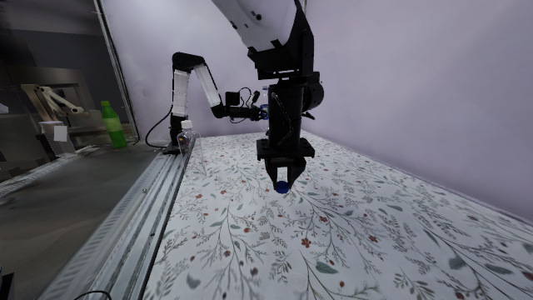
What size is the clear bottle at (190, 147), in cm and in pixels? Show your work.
Real size: about 16.1 cm
Endpoints: (187, 128), (195, 179)
Size in the image = sqrt((195 - 187)^2 + (179 - 128)^2) = 52 px
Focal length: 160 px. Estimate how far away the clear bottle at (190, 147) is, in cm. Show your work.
Distance = focal length * real size / size in the image = 160 * 16.1 / 52 = 49.5 cm
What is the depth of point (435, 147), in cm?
47.8
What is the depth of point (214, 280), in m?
0.24
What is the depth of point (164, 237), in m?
0.31
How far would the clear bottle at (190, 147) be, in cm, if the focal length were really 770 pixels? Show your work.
Distance = focal length * real size / size in the image = 770 * 16.1 / 52 = 238.4 cm
